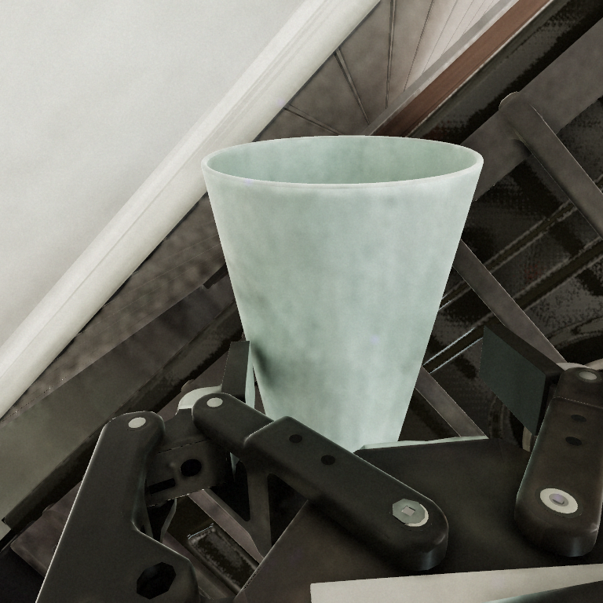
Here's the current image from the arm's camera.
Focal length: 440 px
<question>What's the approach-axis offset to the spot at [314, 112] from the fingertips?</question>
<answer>241mm</answer>
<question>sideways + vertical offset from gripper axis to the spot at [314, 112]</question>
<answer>right: 4mm, then up: 100mm</answer>
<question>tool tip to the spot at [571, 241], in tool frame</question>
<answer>right: 117mm, then up: 28mm, then forward: 54mm</answer>
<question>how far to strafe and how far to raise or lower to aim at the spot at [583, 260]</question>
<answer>right: 132mm, then up: 16mm</answer>
